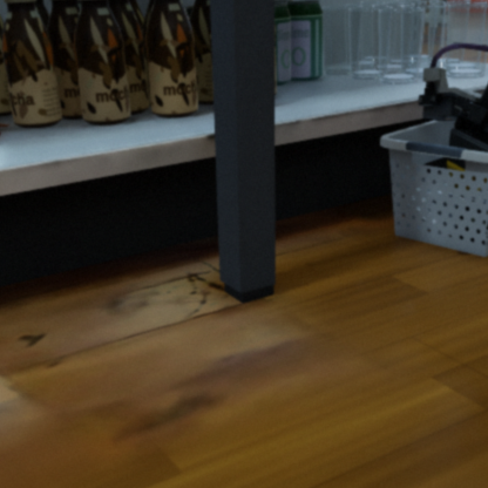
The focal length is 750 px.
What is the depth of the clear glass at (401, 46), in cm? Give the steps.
Real size: about 10.1 cm
Opposite edges: (401, 8), (401, 84)
Apparent size = 84 - 8 = 76 px
Distance from the camera = focal length * real size / apparent size = 750 * 10.1 / 76 = 99.7 cm
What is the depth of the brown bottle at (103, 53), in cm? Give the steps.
Real size: about 5.6 cm
Opposite edges: (75, 56), (124, 51)
Apparent size = sqrt((124 - 75)^2 + (56 - 51)^2) = 49 px
Distance from the camera = focal length * real size / apparent size = 750 * 5.6 / 49 = 85.7 cm
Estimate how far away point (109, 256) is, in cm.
88.6
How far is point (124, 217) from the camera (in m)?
0.88
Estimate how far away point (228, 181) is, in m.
0.72
